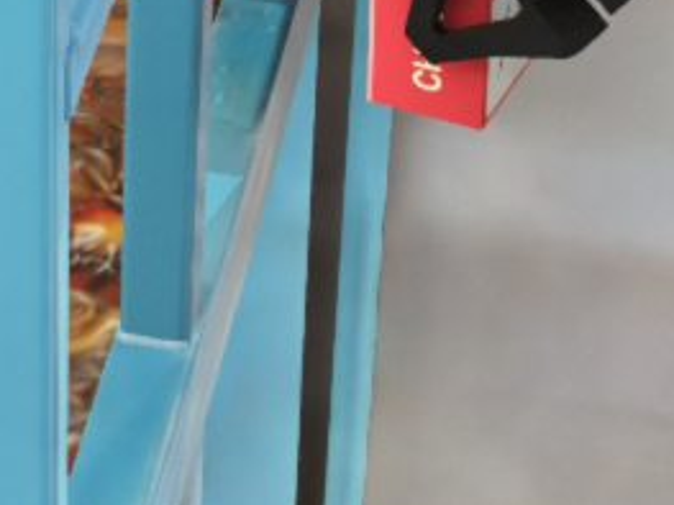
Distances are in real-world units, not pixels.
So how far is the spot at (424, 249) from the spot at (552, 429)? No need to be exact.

15 centimeters

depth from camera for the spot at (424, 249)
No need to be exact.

198 centimeters

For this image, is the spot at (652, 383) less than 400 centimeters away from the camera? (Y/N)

Y

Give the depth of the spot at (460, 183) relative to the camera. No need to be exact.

195 centimeters

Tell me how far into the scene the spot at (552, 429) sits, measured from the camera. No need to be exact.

206 centimeters

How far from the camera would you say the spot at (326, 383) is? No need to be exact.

207 centimeters

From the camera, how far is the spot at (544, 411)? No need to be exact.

205 centimeters

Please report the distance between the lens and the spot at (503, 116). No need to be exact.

191 centimeters

